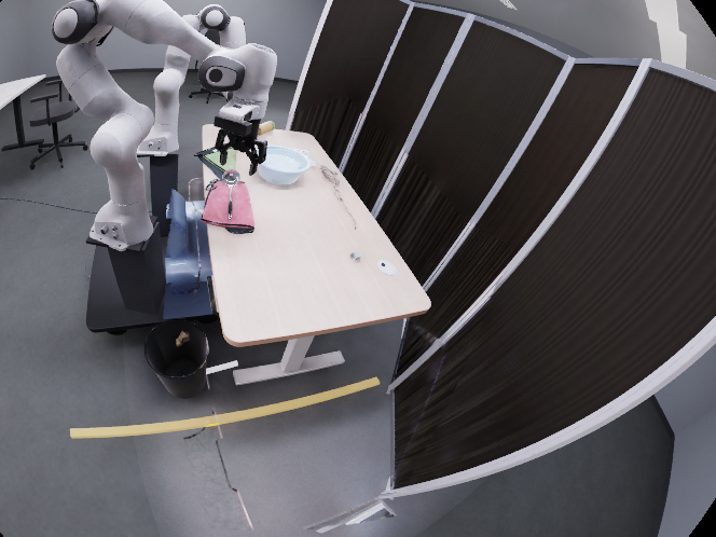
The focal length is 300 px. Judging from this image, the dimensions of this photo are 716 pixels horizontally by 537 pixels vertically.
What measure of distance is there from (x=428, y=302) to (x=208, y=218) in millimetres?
814

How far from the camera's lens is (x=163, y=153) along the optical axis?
107.9cm

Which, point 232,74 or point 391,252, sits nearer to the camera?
point 232,74

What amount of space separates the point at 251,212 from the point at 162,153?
0.608 metres

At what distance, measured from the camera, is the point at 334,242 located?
1.085 m

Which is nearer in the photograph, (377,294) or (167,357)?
(377,294)

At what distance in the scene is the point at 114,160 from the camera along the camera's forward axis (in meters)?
0.487

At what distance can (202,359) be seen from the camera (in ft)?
3.741

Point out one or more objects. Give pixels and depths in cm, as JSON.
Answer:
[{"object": "pink cloth", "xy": [239, 217], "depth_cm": 96.0}, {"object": "black waste bin", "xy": [184, 343], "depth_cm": 111.2}]

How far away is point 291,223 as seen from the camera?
1069 millimetres

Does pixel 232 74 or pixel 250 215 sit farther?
pixel 250 215

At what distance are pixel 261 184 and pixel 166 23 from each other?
80.5 cm

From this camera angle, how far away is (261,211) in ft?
3.461

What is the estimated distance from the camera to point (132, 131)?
20.07 inches

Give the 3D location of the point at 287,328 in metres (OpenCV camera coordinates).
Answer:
(-0.183, 0.156, 0.757)

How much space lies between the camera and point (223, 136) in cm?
67.8

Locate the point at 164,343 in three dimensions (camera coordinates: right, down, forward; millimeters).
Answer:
(-799, 313, 1038)

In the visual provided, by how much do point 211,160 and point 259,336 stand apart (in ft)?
2.943
